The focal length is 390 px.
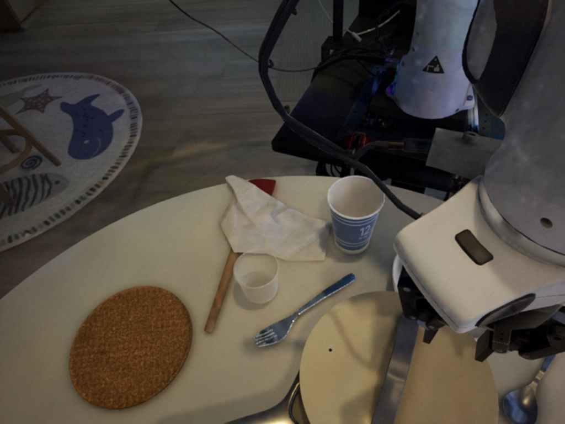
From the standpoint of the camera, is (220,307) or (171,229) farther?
(171,229)

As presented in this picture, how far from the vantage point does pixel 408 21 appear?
1108 mm

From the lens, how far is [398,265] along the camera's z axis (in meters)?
0.602

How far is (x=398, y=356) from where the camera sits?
15.63 inches

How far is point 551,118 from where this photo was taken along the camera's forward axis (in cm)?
16.0

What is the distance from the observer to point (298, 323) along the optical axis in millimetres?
593

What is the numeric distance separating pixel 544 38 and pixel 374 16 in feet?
3.956

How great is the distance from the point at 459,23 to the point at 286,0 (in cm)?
57.1

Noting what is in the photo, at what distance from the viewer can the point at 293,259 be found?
666 millimetres

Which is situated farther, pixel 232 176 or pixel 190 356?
pixel 232 176

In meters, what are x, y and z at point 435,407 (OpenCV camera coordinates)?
(0.153, 0.196, 0.391)

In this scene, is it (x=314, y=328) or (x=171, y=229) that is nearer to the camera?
(x=314, y=328)

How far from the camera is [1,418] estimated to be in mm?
541

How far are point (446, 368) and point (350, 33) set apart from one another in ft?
3.434

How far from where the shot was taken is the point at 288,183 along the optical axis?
2.580ft

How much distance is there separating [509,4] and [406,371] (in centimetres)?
32.6

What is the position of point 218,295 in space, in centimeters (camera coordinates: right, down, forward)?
(-10.3, 13.4, 62.7)
